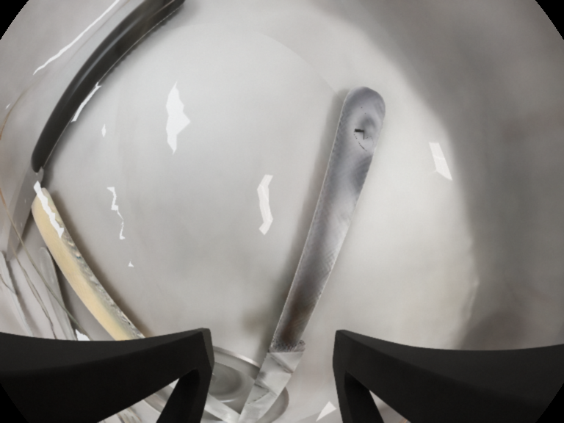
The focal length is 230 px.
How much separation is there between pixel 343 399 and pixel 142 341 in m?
0.052

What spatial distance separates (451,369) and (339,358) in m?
0.044

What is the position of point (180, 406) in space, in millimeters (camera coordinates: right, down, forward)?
(-26, 49, 38)

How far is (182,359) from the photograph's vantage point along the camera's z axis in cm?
4.1

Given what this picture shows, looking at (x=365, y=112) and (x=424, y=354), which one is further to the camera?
(x=365, y=112)

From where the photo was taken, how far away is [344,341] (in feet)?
0.171

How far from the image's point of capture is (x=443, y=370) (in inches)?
0.71

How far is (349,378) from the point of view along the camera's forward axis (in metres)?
0.048

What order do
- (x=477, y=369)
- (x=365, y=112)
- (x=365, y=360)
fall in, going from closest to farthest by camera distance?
(x=477, y=369) < (x=365, y=360) < (x=365, y=112)

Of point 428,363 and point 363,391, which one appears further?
point 363,391

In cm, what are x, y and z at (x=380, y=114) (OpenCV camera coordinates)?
(3.2, -3.2, 6.4)

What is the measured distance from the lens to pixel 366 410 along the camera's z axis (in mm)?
38

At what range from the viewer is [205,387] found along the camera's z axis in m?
0.050

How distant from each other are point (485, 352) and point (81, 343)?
60 millimetres

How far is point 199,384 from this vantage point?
46 millimetres

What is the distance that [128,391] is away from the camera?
22 millimetres

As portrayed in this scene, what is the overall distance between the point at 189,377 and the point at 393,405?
0.051 metres
